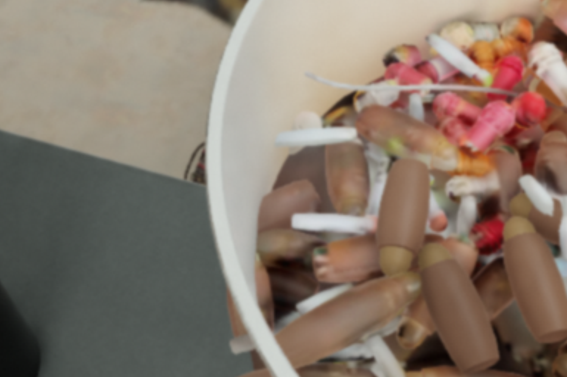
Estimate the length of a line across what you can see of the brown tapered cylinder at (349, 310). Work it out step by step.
Actual size ≈ 1.3 cm
Edges: (340, 294), (364, 337)
Size in pixels = √((364 - 340)² + (337 - 294)²) = 49 px
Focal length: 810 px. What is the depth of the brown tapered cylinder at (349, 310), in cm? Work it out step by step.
Distance from the camera = focal length · actual size / size in pixels = 810 · 1.3 / 49 = 21.5 cm
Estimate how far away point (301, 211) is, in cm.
24.7
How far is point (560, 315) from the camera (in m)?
0.207
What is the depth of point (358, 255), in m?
0.230
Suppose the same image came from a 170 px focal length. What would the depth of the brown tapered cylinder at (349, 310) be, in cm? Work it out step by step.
Distance from the camera = focal length · actual size / size in pixels = 170 · 1.3 / 49 = 4.5 cm
